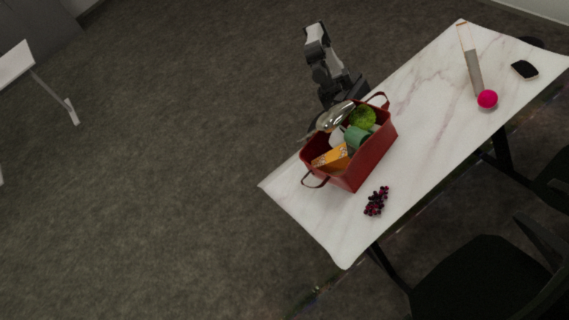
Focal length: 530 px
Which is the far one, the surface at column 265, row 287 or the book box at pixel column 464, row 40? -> the surface at column 265, row 287
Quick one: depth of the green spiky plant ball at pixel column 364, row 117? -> 2.20m
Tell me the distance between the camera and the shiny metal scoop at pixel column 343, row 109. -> 2.19m
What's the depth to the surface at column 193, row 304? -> 3.14m
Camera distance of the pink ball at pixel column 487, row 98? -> 2.10m
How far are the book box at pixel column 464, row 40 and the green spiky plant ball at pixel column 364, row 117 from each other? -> 0.49m
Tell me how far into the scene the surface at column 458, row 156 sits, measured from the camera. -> 2.07m
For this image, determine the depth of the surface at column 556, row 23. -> 3.20m
